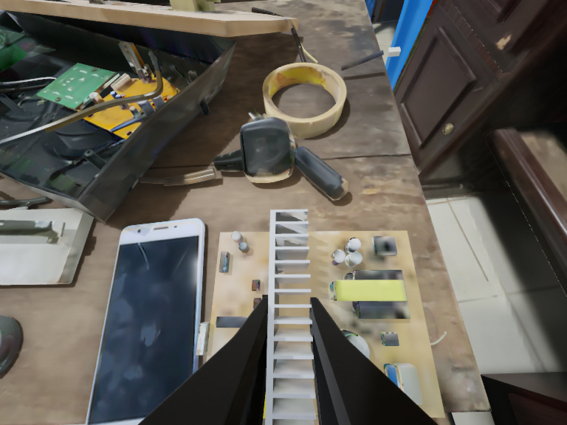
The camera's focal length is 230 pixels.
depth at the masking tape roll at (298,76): 0.260 m
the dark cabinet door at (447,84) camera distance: 0.521 m
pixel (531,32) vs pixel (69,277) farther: Pixel (531,32)
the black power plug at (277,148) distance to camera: 0.203 m
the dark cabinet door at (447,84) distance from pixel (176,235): 0.648 m
